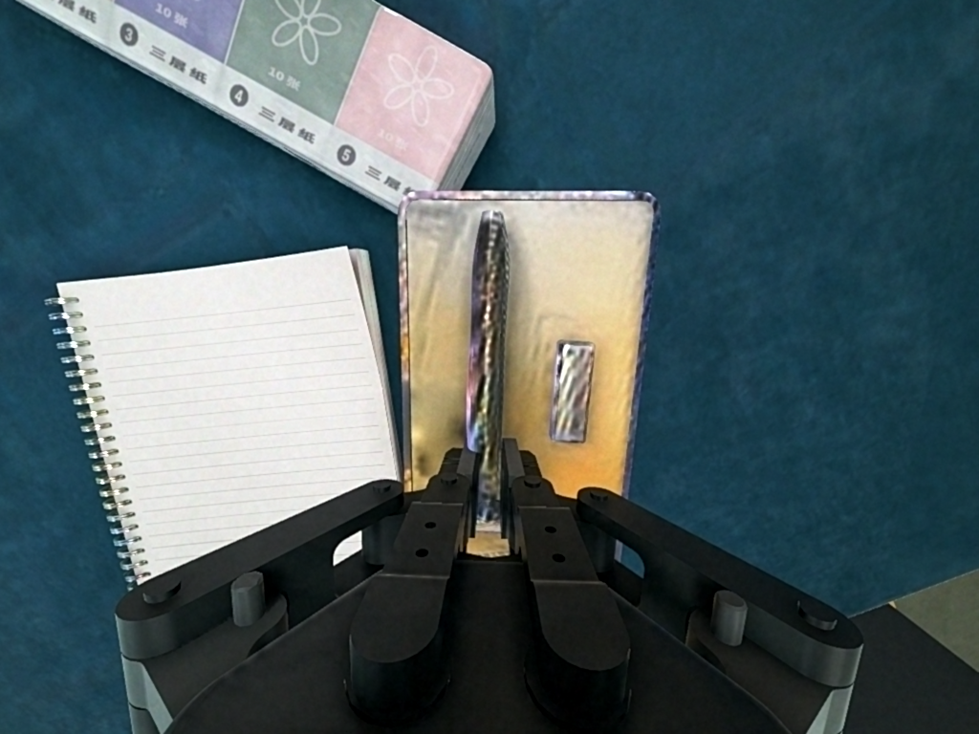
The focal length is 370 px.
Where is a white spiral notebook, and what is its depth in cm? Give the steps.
Pixel: (217, 434)
Edges: (84, 439), (384, 353)
Apparent size = √((384 − 84)² + (439 − 353)²) = 312 px
Actual size ≈ 19.7 cm
Depth = focal length × actual size ÷ apparent size = 370 × 19.7 ÷ 312 = 23.4 cm
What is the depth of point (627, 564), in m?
0.242
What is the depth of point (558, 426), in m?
0.145
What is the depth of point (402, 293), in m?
0.149
